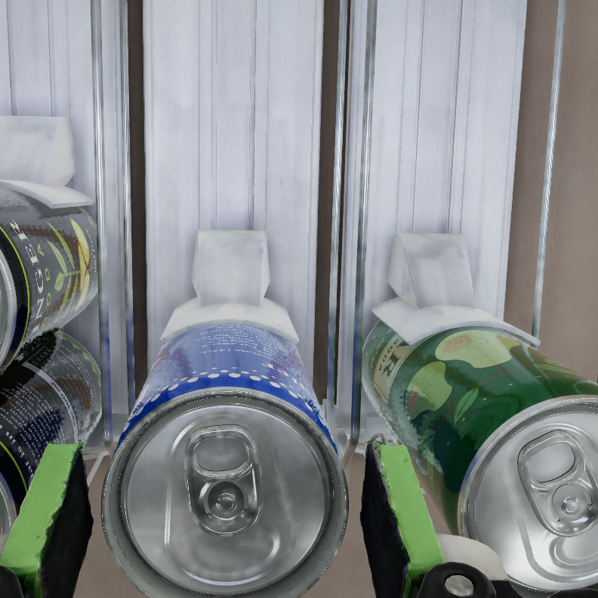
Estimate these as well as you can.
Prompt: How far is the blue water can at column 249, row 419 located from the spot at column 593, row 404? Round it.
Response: Close to 8 centimetres.

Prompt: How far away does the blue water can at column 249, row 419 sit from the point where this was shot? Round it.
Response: 15 centimetres from the camera.

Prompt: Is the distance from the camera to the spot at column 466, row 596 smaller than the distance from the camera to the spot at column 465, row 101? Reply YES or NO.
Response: YES

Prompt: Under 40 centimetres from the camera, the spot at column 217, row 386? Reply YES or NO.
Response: YES

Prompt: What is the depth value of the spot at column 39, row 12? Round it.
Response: Roughly 26 centimetres from the viewpoint.

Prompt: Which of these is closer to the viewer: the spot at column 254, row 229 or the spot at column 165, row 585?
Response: The spot at column 165, row 585 is closer to the camera.

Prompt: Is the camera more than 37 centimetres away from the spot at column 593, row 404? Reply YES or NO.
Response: NO

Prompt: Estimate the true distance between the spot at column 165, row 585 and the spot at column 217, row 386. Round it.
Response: Estimated: 5 centimetres.

